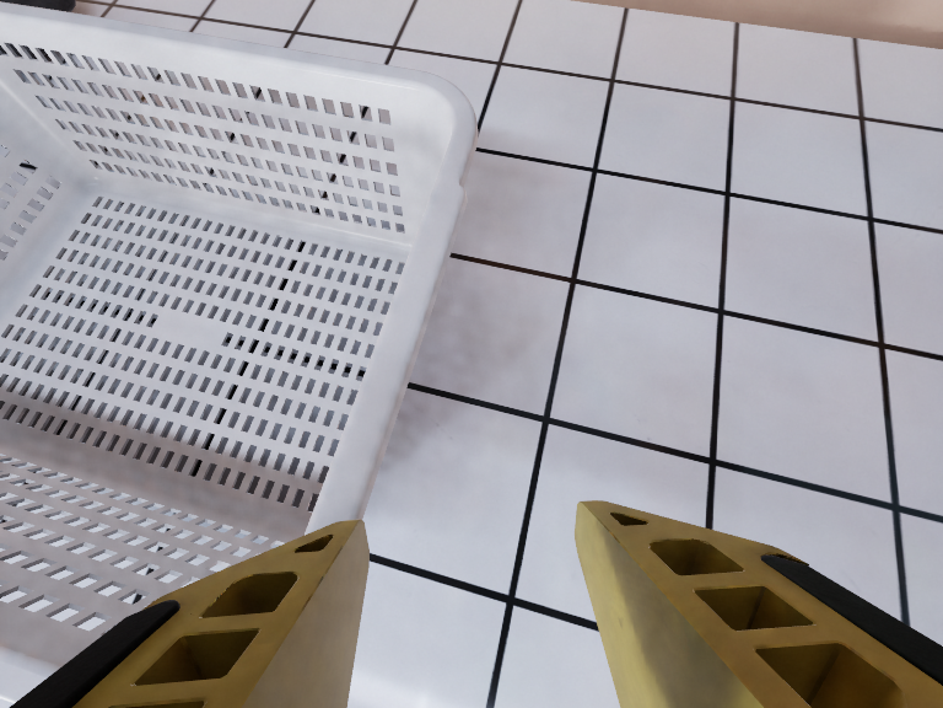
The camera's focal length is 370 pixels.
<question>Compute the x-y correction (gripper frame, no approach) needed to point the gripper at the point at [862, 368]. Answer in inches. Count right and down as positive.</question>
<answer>(10.1, 1.0)</answer>
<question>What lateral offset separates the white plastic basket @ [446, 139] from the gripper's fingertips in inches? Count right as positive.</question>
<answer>-0.2</answer>
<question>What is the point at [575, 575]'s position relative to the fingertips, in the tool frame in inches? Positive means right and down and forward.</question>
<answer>(2.4, 4.6, 2.8)</answer>
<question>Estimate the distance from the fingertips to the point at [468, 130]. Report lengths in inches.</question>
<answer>6.3</answer>
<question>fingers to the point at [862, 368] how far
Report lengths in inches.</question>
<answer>11.4</answer>
